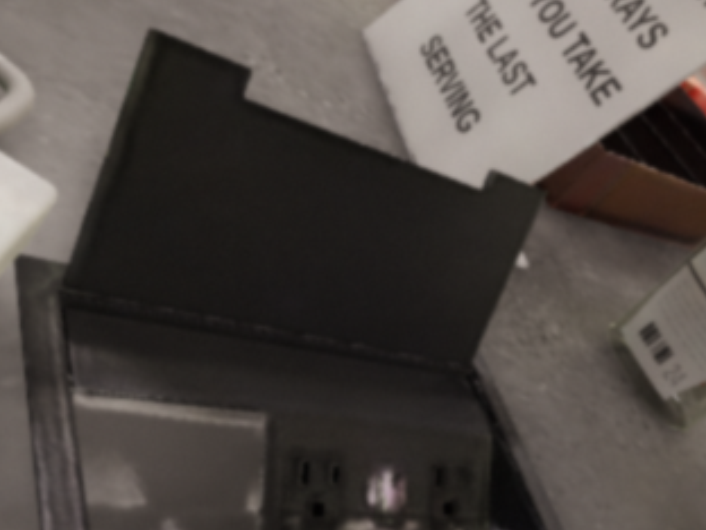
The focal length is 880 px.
Is the white printed sign @ 607,26 more remote from the camera than the black outlet box lid @ 331,218? Yes or no?
yes
Camera distance of the spot at pixel 519,238, in millimetres?
403 millimeters
Camera distance of the spot at pixel 238,123, in millimetres?
307 millimeters
Please give distance of the spot at pixel 691,57 from the black outlet box lid @ 331,218. In millimetres, please.
218 millimeters
